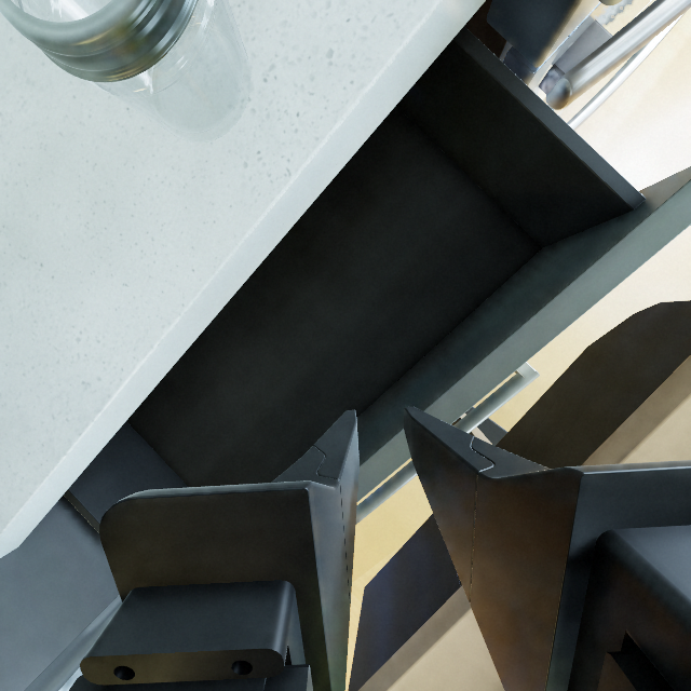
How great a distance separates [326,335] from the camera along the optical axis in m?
0.35

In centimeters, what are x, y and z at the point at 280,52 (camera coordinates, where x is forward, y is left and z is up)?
(15.2, 3.9, 17.5)

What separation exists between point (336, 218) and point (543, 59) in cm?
22.4

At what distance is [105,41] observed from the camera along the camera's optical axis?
95mm

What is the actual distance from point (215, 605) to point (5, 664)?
41.6 centimetres

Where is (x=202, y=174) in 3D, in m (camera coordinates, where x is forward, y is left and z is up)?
(0.166, 0.093, 0.111)

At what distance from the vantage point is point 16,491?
215mm

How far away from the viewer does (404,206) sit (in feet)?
1.05

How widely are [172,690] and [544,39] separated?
36.1cm

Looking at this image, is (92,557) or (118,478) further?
(118,478)

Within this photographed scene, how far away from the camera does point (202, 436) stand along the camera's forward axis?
399 mm

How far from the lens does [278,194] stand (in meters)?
0.16

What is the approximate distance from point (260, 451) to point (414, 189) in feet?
1.38

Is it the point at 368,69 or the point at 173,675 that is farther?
the point at 368,69

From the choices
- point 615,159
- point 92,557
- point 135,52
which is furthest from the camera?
point 615,159

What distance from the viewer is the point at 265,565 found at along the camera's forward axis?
0.04m

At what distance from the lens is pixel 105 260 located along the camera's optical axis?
18.2 cm
